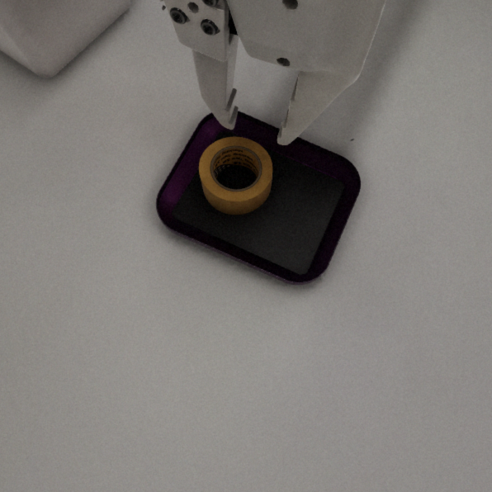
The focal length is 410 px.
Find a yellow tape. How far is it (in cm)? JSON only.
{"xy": [257, 158], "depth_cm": 24.0}
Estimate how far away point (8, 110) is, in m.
0.254
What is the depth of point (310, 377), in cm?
23.1
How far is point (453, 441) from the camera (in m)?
0.231
